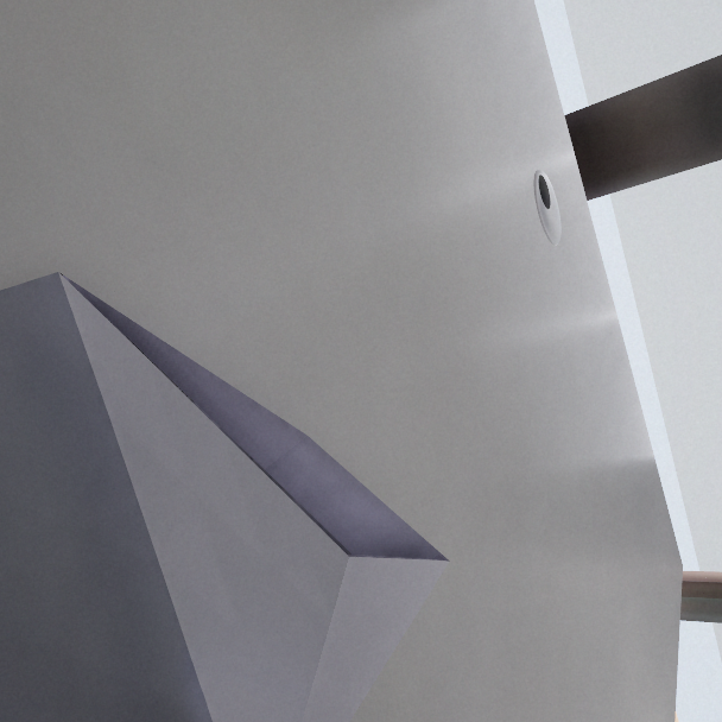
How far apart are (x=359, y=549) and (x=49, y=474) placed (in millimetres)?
73

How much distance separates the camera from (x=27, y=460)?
72mm

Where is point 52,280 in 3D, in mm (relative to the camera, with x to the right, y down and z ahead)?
(-39, -10, 75)

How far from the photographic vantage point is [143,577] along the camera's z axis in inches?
2.84

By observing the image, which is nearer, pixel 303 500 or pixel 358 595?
pixel 358 595

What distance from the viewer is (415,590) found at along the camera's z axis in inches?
4.61

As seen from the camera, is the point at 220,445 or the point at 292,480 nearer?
the point at 220,445

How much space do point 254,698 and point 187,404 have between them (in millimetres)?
39

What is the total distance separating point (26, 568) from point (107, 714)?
2.0cm

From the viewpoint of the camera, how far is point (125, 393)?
0.08 metres

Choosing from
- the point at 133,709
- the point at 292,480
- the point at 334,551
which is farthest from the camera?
the point at 292,480

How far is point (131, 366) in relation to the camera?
0.08 meters

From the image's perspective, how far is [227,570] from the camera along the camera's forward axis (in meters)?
0.08

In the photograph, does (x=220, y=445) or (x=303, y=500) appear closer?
(x=220, y=445)

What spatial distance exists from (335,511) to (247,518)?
4.1 centimetres

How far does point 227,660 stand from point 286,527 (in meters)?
0.02

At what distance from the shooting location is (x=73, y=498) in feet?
0.24

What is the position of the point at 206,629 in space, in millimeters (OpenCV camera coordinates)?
(-19, 34, 74)

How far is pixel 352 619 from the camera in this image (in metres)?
0.09

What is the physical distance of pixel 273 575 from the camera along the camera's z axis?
0.08m

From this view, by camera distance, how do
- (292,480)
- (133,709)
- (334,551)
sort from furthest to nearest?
(292,480), (334,551), (133,709)

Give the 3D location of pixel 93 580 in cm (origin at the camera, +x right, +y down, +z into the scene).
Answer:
(-3.2, 2.6, 7.1)
